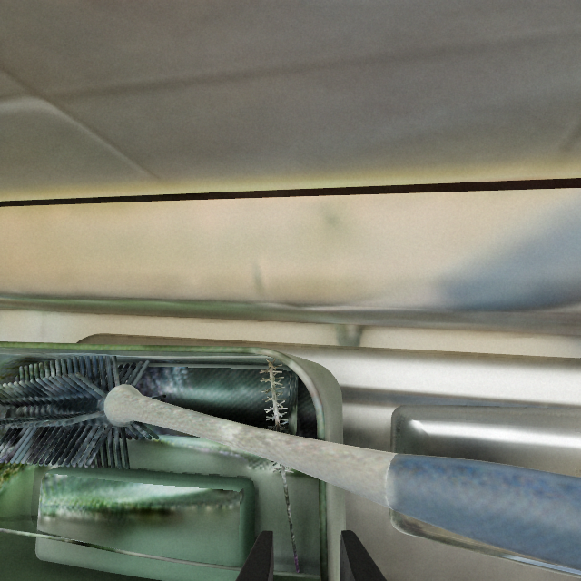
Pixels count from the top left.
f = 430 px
What's the distance between the blue long handled brush seen at column 548, row 502 and the thin straw brush seen at column 274, row 398 in centimetres? Leave out the unit. -> 9.1
Is the thin curved strand seen at column 36, row 535 more distant from the camera than 40 centimeters? -> No.
Which has more distance from the camera: the blue long handled brush seen at column 548, row 502 or the thin straw brush seen at column 274, row 398? -> thin straw brush
What's the camera's distance to the spot at pixel column 61, row 507 in centimetres? Leave out the unit. -> 20.0
Judging from the image, how far is the thin curved strand seen at column 36, row 535 from the spot at pixel column 104, row 478 in centimetres? Leave out the unit. -> 3.8
